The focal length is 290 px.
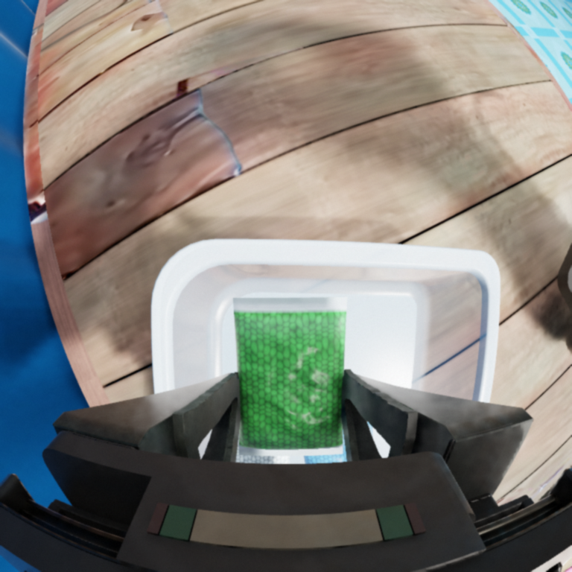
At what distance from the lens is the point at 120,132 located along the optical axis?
17.5 centimetres

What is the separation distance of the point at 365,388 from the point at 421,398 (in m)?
0.019

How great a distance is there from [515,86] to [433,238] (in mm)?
198

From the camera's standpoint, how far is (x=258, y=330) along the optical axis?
0.109 meters

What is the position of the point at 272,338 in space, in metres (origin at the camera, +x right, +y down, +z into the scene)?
(-0.005, 0.019, 0.108)

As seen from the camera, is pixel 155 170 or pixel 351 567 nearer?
pixel 351 567

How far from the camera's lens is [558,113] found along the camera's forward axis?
169mm

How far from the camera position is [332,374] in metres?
0.108

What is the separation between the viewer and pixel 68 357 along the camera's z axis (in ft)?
0.561

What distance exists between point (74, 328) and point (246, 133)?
179 mm

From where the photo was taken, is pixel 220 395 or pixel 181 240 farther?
pixel 181 240

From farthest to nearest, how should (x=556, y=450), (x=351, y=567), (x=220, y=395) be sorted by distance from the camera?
(x=556, y=450) > (x=220, y=395) > (x=351, y=567)

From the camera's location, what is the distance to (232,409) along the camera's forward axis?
0.105m

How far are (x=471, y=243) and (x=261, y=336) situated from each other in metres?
0.152

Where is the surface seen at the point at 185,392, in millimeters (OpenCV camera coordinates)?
(-27, 29, 73)

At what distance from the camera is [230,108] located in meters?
0.172

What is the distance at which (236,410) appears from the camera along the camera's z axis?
0.105 meters
